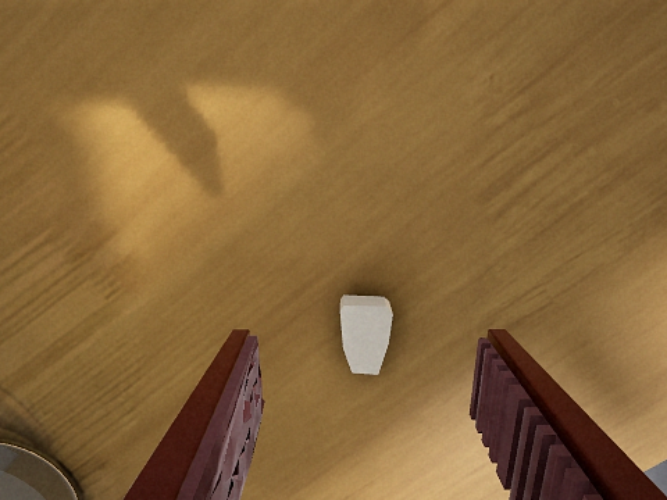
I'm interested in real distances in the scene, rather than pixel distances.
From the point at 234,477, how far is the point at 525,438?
49mm

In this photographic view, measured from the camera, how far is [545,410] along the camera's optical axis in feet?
0.204

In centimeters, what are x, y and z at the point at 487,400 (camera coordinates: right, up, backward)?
(3.2, -3.2, -7.9)

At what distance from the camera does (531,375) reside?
0.227 ft

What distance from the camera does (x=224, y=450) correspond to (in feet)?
0.194

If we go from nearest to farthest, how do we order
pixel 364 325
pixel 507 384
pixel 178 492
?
1. pixel 178 492
2. pixel 507 384
3. pixel 364 325

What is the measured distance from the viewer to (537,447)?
59 millimetres

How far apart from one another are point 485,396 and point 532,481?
2.1 cm

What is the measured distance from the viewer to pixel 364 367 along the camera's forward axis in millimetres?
160

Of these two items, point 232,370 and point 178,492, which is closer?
point 178,492

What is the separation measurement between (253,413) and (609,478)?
6.0 cm

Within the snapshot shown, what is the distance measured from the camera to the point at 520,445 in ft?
0.211

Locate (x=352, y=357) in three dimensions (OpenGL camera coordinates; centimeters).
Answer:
(0.8, -4.7, -15.9)

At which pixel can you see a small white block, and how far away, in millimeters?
(363, 354), 158 millimeters

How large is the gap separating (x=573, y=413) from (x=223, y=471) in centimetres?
5.5

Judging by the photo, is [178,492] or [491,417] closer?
[178,492]

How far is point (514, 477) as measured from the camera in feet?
0.218

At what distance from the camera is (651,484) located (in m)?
0.048
